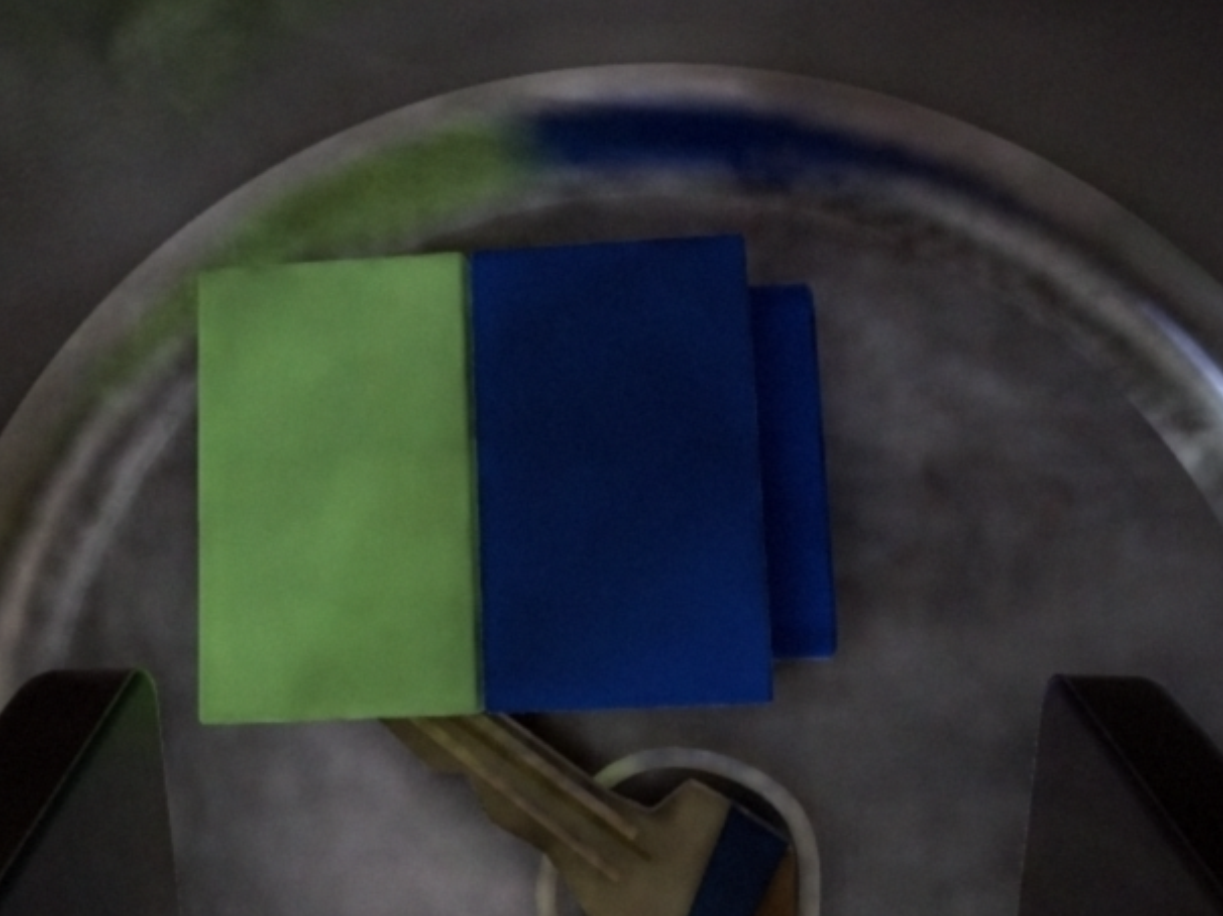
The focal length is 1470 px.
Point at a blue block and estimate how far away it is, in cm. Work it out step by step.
Pixel: (662, 559)
Opposite edges: (644, 240), (662, 707)
Size in pixels = √((662 − 644)² + (707 − 240)²) = 467 px
True size ≈ 3.1 cm
Distance from the camera = focal length × true size / size in pixels = 1470 × 3.1 / 467 = 9.8 cm
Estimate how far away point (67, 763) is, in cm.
7.3
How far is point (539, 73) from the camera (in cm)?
12.4
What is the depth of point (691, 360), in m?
0.10
